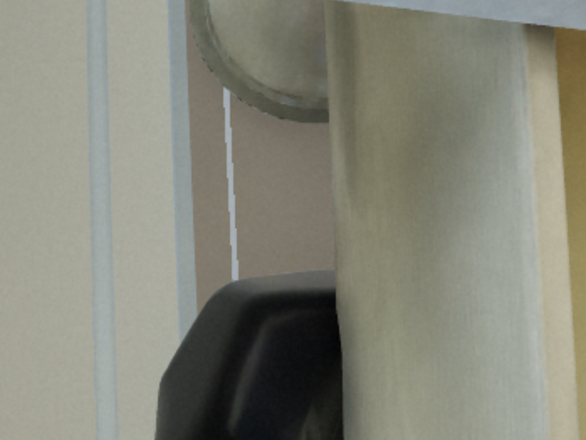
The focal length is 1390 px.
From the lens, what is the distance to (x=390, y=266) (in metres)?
0.188

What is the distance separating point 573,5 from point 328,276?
89 millimetres

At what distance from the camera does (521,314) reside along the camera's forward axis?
0.502 feet

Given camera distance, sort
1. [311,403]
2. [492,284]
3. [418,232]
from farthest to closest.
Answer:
[311,403], [418,232], [492,284]

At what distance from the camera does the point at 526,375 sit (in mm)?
151

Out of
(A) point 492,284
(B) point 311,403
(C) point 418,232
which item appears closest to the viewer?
(A) point 492,284

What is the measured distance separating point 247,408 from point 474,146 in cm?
5.7

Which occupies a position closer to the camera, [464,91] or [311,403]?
[464,91]

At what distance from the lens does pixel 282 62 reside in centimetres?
26.5

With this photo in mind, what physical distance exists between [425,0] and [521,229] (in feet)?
0.090

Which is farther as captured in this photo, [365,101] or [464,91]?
[365,101]

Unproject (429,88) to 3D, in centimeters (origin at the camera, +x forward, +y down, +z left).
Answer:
(17.9, -1.7, -1.8)

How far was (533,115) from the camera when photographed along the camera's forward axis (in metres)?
0.154

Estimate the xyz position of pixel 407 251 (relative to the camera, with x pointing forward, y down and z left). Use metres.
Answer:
(0.183, 0.004, -0.015)

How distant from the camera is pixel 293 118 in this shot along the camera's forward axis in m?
0.276

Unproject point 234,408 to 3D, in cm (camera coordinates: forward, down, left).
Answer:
(20.0, 2.7, 0.9)

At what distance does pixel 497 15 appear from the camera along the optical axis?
0.492ft

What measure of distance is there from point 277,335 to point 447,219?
4.2 centimetres

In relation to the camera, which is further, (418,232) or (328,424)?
(328,424)

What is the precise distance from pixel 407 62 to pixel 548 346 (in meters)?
0.052

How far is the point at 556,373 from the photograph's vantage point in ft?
0.487

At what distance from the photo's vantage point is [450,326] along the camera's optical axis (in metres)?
0.170
